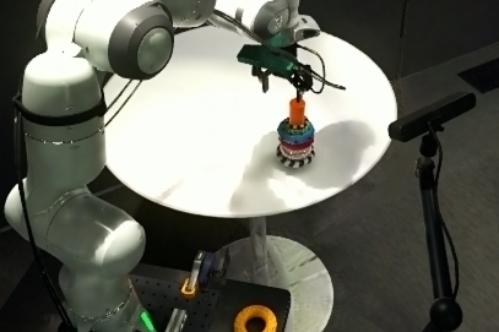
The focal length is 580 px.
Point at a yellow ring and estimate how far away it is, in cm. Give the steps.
Position in the image: (266, 316)
Opposite edges: (234, 325), (277, 325)
Size in pixels = 277 − 234 = 43 px
Physical size ≈ 8.9 cm
Depth = focal length × physical size ÷ size in pixels = 580 × 8.9 ÷ 43 = 120.0 cm
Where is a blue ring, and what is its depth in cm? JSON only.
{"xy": [288, 136], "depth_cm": 148.1}
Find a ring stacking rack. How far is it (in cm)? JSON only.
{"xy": [285, 162], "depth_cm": 153.2}
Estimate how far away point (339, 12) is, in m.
3.039
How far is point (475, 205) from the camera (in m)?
2.843
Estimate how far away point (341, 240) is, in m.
2.670
